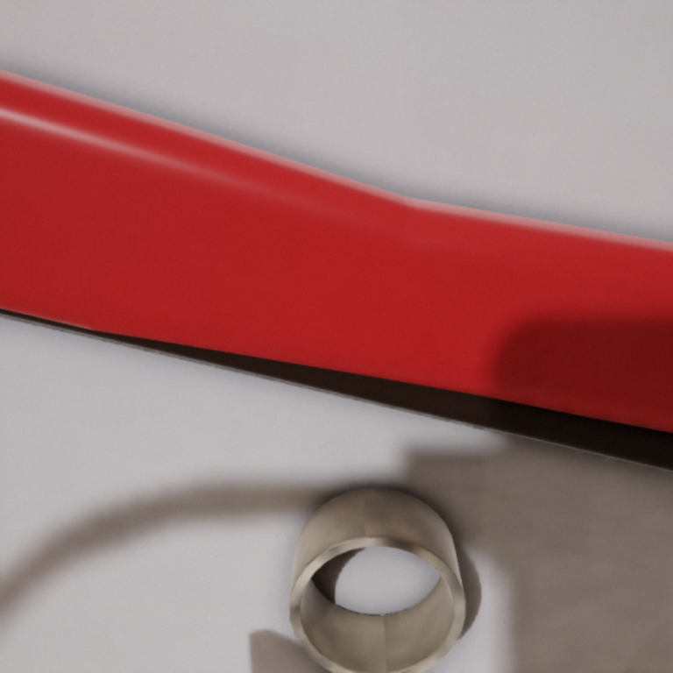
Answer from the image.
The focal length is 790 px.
Q: The single ring located at column 403, row 642 or the surface at column 501, row 73, farther from camera?
A: the single ring located at column 403, row 642 B: the surface at column 501, row 73
A: A
Q: Please report the distance between the lens and the surface at column 103, row 30.
A: 18.4 cm B: 10.1 cm
A: B
Q: How far is the single ring located at column 403, row 642 away from the surface at column 449, row 641?
A: 1.0 cm
Q: I need to know if the surface at column 538, row 481 is closer than 23 cm to the camera.
A: Yes B: No
A: A
Q: Of the two, the surface at column 139, row 251 and the surface at column 449, row 641, which is closest to the camera?
A: the surface at column 449, row 641 B: the surface at column 139, row 251
A: B
Q: What distance is the surface at column 489, row 396 from the camera at?
A: 10.1 cm B: 4.9 cm
A: A
Q: what is distance of the surface at column 579, row 243 to the camera
A: 14.0 cm B: 6.4 cm C: 9.5 cm
A: C
